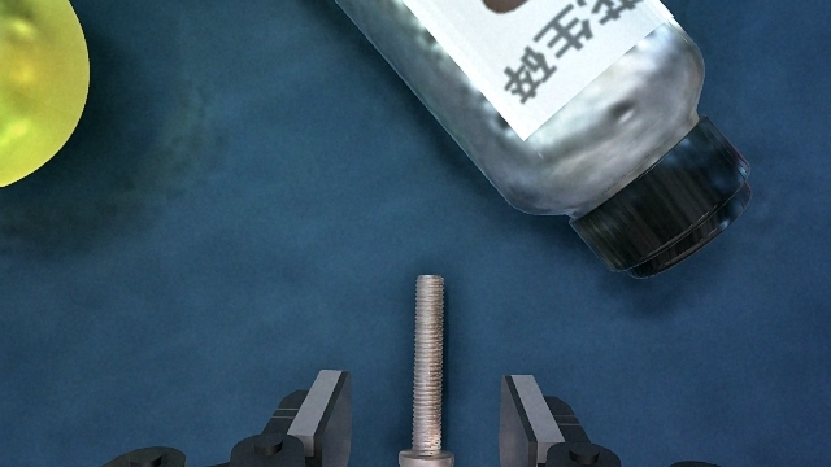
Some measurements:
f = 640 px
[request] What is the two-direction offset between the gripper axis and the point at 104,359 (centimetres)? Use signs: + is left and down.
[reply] 9.2, -0.2
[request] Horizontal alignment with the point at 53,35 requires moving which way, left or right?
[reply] left
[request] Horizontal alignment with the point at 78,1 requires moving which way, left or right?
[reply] left
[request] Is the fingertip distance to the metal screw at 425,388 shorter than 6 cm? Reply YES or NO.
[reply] YES.
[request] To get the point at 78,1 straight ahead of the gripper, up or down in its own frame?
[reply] up
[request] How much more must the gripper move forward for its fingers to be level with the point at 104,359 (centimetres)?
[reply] 3.4
